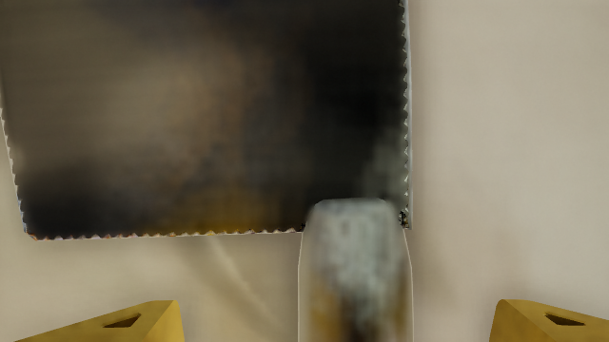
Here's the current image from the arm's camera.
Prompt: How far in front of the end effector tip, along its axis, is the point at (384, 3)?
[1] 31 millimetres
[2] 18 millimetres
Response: [2] 18 millimetres

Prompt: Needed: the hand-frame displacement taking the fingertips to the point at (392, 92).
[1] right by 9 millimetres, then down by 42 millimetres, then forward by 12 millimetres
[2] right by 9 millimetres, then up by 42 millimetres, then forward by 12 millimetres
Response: [2] right by 9 millimetres, then up by 42 millimetres, then forward by 12 millimetres

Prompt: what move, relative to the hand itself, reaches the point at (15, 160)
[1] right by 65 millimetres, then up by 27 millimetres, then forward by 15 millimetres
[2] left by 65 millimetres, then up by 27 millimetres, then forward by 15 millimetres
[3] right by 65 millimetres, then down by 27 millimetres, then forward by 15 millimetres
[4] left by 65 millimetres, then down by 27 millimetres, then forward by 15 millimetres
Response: [2] left by 65 millimetres, then up by 27 millimetres, then forward by 15 millimetres

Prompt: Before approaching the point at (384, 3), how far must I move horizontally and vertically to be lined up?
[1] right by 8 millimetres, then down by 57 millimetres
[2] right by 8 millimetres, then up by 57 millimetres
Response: [2] right by 8 millimetres, then up by 57 millimetres

